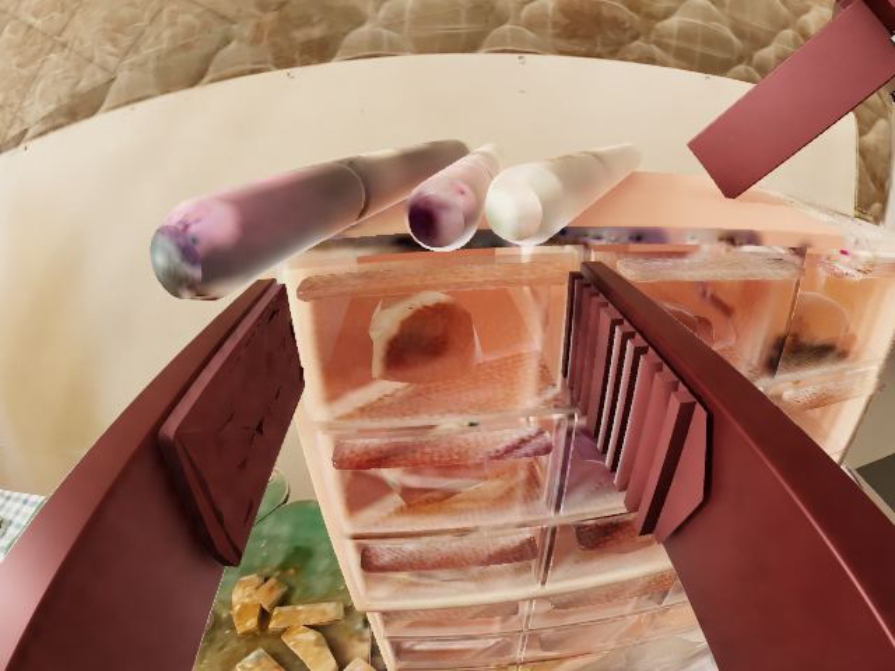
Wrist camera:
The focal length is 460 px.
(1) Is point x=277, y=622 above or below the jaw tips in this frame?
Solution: Point x=277, y=622 appears below the jaw tips in the frame.
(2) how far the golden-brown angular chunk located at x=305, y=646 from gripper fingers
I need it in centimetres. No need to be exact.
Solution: Approximately 23 centimetres.
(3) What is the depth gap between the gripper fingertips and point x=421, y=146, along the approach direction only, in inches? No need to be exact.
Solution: Estimated 2 inches.
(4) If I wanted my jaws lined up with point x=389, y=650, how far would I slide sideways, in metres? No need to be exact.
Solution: My estimate is 0.02 metres to the left.
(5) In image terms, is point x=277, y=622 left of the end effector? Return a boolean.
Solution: True
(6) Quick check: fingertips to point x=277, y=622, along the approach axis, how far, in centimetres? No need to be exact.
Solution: Roughly 6 centimetres ahead of the tips.
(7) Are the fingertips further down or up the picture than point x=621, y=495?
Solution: In the picture, the fingertips appear further up.
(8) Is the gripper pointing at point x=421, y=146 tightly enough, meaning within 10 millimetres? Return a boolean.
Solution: False
